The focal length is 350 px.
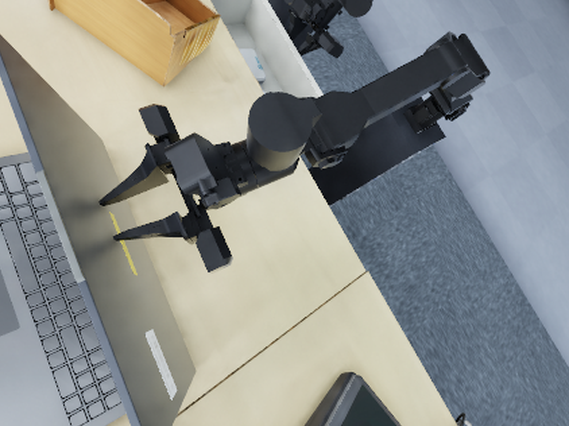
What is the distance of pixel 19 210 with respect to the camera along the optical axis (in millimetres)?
443

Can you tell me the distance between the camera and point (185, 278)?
1.692 ft

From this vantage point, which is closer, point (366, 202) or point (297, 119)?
point (297, 119)

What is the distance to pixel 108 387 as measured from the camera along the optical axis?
1.400 feet

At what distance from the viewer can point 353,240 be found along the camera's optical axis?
1580mm

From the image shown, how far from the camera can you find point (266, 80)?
2.776ft

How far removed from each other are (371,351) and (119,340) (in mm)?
462

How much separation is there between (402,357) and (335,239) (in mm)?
246

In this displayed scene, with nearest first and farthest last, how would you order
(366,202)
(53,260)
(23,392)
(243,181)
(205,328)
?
1. (243,181)
2. (23,392)
3. (53,260)
4. (205,328)
5. (366,202)

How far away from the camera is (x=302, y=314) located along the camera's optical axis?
57.4 cm

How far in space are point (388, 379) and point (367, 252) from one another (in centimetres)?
101.3

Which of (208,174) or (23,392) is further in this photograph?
(23,392)

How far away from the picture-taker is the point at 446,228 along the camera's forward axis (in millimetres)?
1861

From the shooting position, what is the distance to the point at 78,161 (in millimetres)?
356

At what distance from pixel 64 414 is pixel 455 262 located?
5.961 feet

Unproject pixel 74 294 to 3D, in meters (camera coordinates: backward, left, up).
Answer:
(-0.441, 0.258, -0.100)

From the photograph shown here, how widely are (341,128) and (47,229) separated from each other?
38.7 cm

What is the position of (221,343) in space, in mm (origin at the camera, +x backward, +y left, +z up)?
(-510, 90, -188)

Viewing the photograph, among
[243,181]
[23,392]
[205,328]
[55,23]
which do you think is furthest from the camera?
[55,23]

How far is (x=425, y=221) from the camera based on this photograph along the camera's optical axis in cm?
180.8

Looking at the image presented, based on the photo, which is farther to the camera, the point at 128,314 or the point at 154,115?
the point at 154,115

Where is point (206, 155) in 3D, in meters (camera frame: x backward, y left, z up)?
(-0.314, 0.070, 0.052)

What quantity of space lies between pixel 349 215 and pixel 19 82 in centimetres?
143.2
